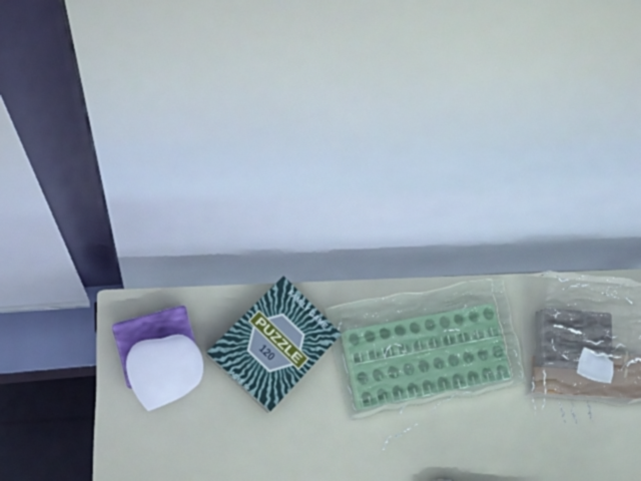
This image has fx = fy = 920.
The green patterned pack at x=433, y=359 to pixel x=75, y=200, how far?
0.62 m
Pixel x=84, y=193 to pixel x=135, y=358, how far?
0.27 m
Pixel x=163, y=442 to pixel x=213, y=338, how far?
0.18 m
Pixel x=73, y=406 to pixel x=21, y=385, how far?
0.13 m
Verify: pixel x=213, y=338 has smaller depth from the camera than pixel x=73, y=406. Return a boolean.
true
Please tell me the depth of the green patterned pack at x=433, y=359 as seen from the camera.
1.51 m
